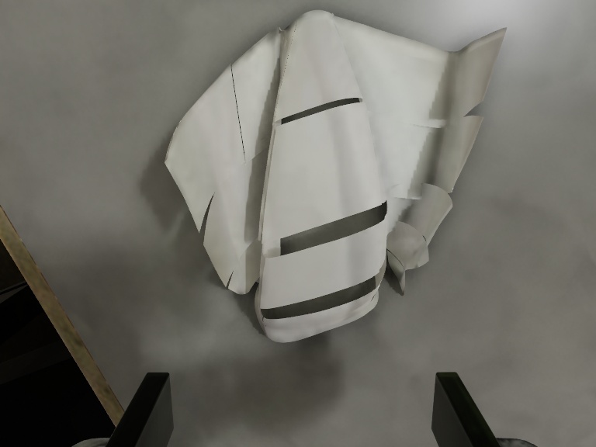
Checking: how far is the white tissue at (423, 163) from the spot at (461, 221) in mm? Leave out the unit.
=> 38
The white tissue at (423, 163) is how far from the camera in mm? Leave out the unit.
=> 214
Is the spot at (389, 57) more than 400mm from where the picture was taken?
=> no
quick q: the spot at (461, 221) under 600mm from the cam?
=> yes
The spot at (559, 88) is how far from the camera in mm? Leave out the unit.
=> 214
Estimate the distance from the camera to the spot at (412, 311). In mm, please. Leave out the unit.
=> 242
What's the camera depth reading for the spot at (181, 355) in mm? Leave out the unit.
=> 249
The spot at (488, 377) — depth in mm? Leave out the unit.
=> 251
